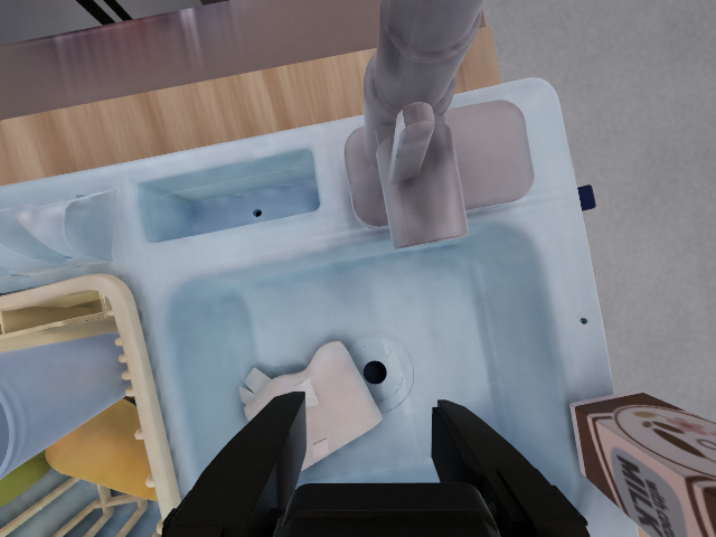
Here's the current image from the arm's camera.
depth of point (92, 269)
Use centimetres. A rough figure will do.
12
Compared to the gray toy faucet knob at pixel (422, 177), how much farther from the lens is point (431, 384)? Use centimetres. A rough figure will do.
11
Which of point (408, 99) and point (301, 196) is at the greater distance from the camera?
point (301, 196)
